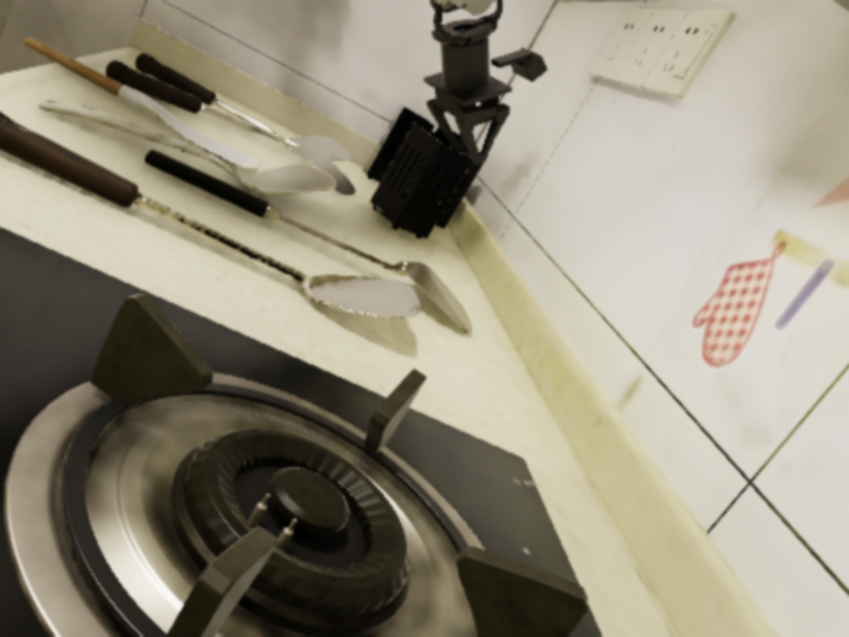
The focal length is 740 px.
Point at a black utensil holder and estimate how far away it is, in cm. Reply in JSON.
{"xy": [404, 167], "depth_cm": 104.4}
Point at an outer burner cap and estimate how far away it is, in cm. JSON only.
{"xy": [342, 586], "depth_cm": 28.3}
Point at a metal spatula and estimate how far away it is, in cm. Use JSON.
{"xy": [418, 269], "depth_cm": 74.4}
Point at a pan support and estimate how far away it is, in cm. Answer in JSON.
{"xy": [156, 370], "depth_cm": 32.8}
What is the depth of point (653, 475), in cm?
50.6
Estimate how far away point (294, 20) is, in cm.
123.5
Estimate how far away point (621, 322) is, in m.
0.65
